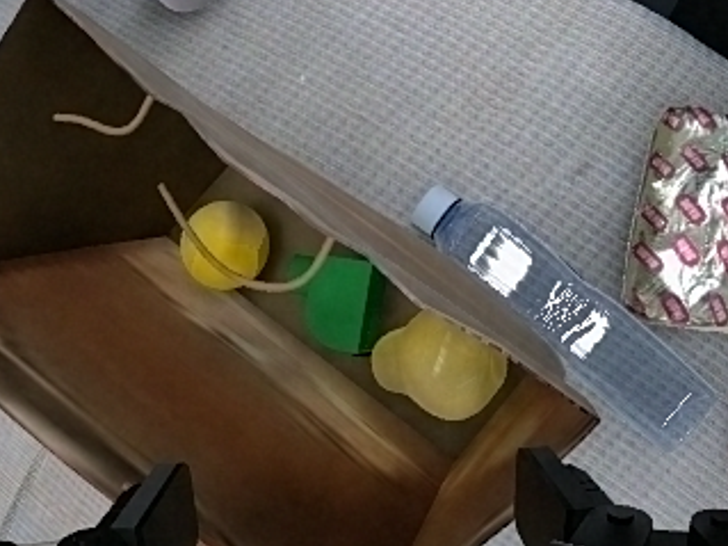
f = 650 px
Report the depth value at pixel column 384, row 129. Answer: 47.9 centimetres
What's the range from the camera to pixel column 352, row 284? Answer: 40.6 centimetres
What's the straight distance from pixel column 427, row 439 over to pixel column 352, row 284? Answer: 13.3 centimetres
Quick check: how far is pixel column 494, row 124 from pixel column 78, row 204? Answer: 29.0 centimetres
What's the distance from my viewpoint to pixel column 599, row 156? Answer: 44.6 centimetres
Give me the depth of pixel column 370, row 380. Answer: 46.5 centimetres
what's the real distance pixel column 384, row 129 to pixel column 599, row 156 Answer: 15.8 centimetres
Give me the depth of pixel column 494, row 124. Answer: 46.3 centimetres
